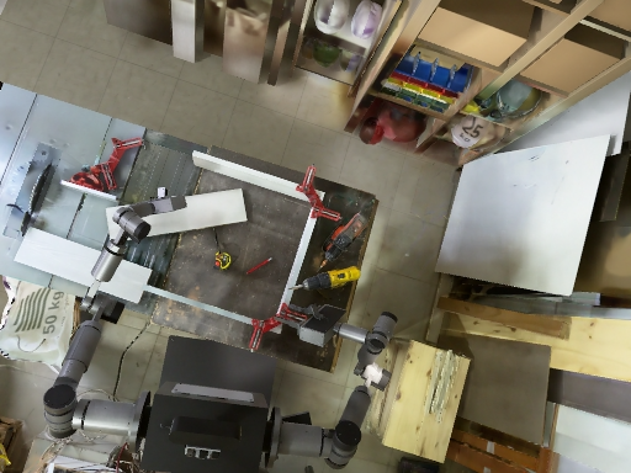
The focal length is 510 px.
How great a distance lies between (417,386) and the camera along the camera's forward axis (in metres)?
2.432

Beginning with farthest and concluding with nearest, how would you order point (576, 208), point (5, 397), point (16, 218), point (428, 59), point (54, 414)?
point (5, 397)
point (428, 59)
point (576, 208)
point (16, 218)
point (54, 414)

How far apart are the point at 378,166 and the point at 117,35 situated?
1621 mm

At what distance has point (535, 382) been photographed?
217.7cm

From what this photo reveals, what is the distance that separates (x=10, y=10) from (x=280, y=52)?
4.834 ft

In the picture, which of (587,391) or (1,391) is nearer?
(587,391)

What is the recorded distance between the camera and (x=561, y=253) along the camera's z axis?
81.77 inches

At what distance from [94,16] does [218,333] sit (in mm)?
2036

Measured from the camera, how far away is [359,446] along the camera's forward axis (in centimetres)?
267.0

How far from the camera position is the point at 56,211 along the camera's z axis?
1.755 m

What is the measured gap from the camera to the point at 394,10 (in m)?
2.088

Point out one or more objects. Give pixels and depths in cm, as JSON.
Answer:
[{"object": "large white sheet", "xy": [504, 240], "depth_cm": 240.9}, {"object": "white board", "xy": [58, 248], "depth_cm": 171.9}, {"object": "yellow cordless drill", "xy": [338, 281], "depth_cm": 166.8}]

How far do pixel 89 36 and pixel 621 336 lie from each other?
2.923 metres

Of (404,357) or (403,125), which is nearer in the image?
(404,357)

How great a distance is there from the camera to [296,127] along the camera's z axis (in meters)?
2.868

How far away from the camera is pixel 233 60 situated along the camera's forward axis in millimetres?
2745

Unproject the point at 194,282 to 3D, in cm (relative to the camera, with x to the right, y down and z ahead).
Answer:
(-43.0, 16.4, 179.2)

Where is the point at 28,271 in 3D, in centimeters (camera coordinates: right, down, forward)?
(-97.0, 11.9, 171.4)
